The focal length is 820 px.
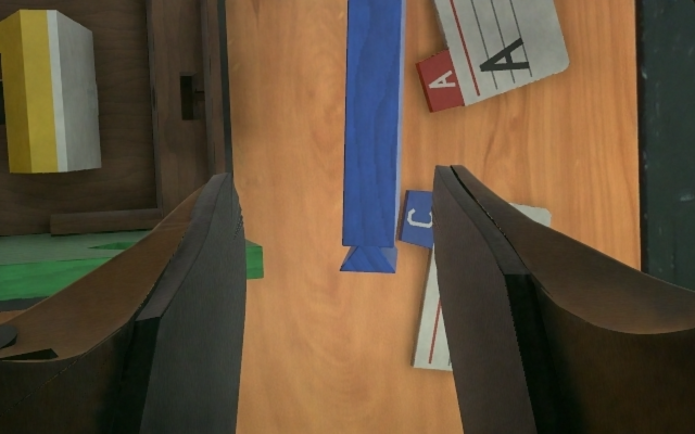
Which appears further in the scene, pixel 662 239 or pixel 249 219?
pixel 662 239

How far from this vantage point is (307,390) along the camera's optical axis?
0.38 meters

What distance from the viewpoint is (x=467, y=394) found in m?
0.13

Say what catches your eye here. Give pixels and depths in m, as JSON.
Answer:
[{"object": "card", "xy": [500, 36], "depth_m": 0.393}, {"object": "yellow white block", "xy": [53, 92], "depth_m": 0.266}]

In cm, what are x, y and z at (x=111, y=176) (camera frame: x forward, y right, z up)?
(32.0, -9.2, 1.6)

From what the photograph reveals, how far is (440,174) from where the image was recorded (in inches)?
5.44

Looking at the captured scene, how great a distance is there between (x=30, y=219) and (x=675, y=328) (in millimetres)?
288

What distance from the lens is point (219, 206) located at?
0.13 meters

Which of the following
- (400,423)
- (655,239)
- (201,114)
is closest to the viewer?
(201,114)

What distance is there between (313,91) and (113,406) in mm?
304

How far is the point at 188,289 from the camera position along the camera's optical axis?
0.316ft

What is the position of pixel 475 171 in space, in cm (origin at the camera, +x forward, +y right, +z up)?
(39.9, 6.2, 2.2)

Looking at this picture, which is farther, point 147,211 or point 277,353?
point 277,353

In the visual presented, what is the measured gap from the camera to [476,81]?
390 mm

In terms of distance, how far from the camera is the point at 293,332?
1.227 feet

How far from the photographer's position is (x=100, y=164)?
31.6 centimetres

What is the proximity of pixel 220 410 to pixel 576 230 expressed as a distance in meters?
0.33

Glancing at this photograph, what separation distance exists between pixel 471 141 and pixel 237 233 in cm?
26.8
